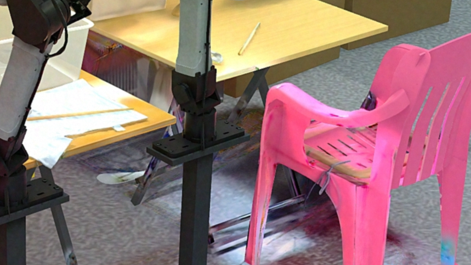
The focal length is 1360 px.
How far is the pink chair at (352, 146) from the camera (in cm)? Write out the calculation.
Physical size ≈ 51.4 cm
Opposite edges: (262, 126), (465, 172)
Size in the image = √((465 − 262)² + (172 − 126)²) = 208 px
Depth = focal length × physical size ÷ size in the image = 1360 × 51.4 ÷ 208 = 336.1 cm
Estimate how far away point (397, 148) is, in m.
2.997
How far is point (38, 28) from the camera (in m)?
2.237
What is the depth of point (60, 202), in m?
2.486
